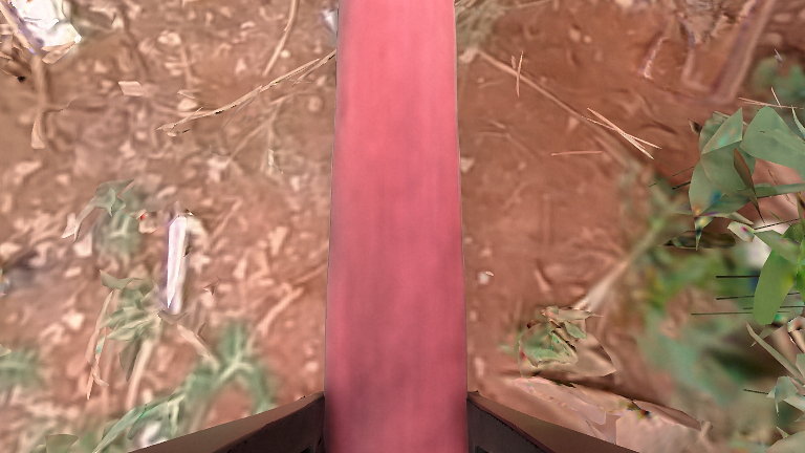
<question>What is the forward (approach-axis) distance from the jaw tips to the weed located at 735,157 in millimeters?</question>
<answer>24 millimetres</answer>
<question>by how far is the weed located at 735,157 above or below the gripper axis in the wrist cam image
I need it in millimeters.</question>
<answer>92 millimetres up</answer>
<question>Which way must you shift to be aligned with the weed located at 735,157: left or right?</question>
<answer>Right</answer>
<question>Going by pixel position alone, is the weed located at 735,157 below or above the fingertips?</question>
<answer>Above</answer>
